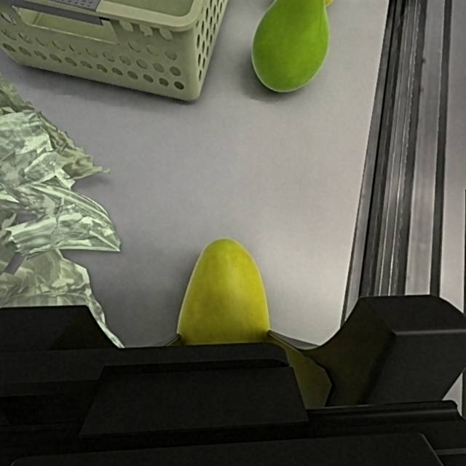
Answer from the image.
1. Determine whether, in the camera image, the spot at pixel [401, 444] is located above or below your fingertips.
Below.
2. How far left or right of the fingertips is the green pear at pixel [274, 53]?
50 mm to the right.
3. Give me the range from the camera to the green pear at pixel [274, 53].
196 mm.
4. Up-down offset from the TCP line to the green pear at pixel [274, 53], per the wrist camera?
181 mm up.
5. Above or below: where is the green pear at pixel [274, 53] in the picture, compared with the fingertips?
Above.
